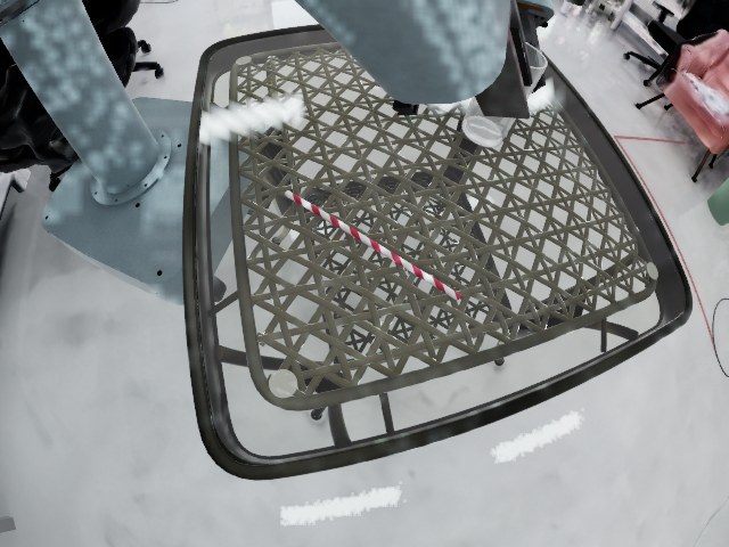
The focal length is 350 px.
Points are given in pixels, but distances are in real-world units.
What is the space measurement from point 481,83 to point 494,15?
0.021m

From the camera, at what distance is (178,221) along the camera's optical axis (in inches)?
25.96

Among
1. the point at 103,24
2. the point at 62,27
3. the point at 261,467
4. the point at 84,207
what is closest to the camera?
the point at 261,467

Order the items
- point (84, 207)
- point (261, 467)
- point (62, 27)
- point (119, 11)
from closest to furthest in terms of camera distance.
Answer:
point (261, 467), point (62, 27), point (84, 207), point (119, 11)

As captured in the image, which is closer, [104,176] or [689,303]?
[689,303]

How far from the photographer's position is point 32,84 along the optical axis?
1.139 ft

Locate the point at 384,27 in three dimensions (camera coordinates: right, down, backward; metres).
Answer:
(0.005, -0.056, -0.065)

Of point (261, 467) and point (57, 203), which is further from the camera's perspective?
point (57, 203)

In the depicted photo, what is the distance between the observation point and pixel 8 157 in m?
0.626

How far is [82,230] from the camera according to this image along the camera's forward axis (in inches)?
25.07

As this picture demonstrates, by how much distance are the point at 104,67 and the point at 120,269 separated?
41.8 centimetres

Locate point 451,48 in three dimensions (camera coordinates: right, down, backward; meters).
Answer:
(0.021, -0.055, -0.071)

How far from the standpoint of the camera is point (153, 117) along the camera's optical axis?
0.781 metres

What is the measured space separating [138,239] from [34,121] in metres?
0.373

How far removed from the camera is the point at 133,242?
0.635m

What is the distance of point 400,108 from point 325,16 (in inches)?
1.77

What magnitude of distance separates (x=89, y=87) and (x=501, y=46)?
707mm

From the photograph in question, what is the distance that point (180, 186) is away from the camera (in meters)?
0.694

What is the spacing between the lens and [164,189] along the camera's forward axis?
2.260ft

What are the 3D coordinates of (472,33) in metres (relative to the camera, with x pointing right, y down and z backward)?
(0.026, -0.059, -0.068)

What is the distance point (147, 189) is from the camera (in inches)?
26.80

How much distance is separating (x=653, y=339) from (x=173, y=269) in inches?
31.36

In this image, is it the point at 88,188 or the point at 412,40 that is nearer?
the point at 412,40
